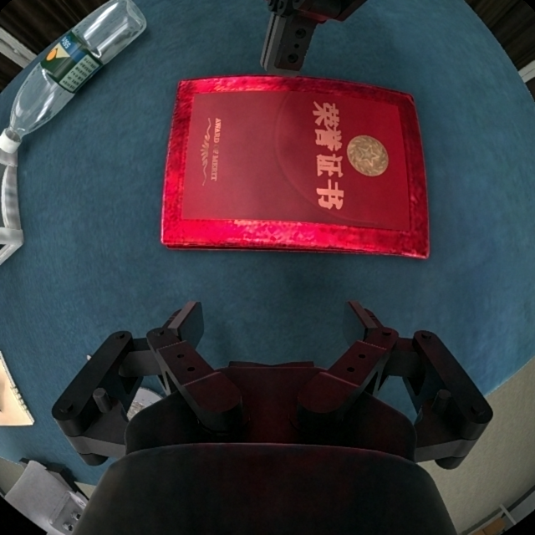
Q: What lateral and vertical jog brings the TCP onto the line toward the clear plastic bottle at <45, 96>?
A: Left: 0.238 m, up: 0.202 m
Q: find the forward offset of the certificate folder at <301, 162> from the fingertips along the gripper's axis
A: 0.053 m
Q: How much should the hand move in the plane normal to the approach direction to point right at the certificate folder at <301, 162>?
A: Right: 0.021 m, up: 0.097 m
